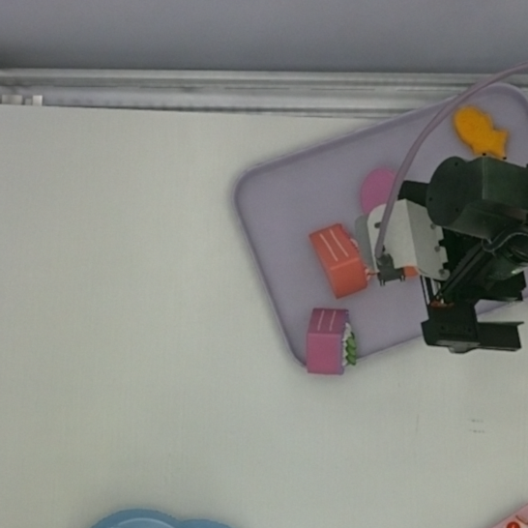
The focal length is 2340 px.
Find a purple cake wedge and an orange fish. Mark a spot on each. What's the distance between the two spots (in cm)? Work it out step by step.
Purple cake wedge: pixel (333, 354), depth: about 219.0 cm
Orange fish: pixel (473, 129), depth: about 229.5 cm
Offset across the image: about 25.6 cm
Depth offset = 229.5 - 219.0 = 10.5 cm
Distance = sqrt(offset across the image^2 + depth offset^2) = sqrt(25.6^2 + 10.5^2) = 27.7 cm
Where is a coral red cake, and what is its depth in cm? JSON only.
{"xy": [339, 264], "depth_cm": 221.4}
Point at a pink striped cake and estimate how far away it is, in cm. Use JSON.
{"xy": [520, 522], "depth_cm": 216.0}
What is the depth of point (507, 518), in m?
2.167
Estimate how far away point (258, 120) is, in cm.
230.7
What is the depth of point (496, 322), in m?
1.959
